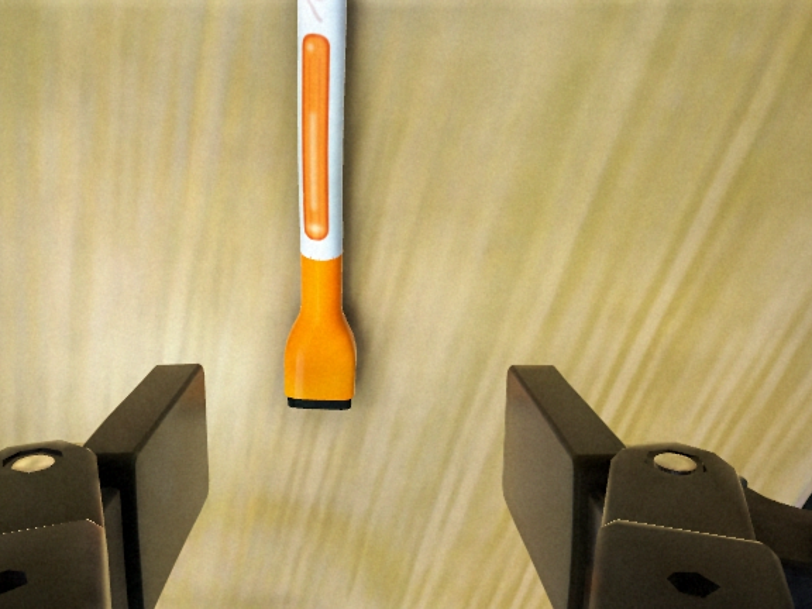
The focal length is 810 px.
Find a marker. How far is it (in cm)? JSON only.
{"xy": [322, 241], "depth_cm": 19.4}
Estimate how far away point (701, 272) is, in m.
0.21
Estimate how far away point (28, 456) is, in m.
0.08
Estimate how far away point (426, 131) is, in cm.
19.1
